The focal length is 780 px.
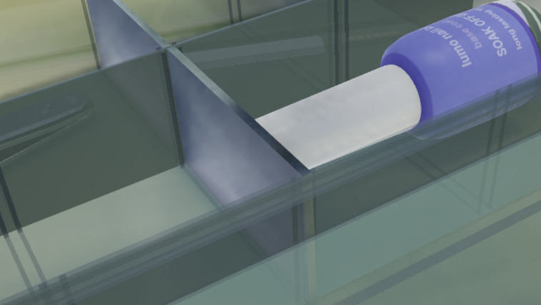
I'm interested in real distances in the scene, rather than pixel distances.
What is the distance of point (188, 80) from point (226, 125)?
1.8cm

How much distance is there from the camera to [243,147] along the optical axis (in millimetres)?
164

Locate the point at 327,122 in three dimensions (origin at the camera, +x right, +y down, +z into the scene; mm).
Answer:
(13, -7, 180)

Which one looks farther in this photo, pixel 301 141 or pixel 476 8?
pixel 476 8

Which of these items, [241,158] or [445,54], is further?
[445,54]

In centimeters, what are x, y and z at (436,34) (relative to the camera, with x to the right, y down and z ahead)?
(4.1, -2.9, 19.2)

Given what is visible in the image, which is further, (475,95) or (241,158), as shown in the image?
(475,95)

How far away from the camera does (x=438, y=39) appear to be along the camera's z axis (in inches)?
7.51

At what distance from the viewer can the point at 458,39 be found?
191 mm

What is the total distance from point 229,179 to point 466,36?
69mm

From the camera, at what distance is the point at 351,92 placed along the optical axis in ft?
0.61

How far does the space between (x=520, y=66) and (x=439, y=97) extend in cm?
2.4

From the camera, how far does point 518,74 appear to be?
0.19m

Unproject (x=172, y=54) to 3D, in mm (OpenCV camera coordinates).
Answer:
(-23, -23, 184)

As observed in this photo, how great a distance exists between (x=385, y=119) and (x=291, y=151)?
0.084ft

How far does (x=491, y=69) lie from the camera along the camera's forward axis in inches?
7.50

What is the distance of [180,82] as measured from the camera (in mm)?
186

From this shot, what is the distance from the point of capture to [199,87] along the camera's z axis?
0.17m

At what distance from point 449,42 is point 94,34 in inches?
4.52

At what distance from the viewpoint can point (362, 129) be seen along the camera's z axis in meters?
0.18

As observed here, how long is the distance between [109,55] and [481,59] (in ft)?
0.37
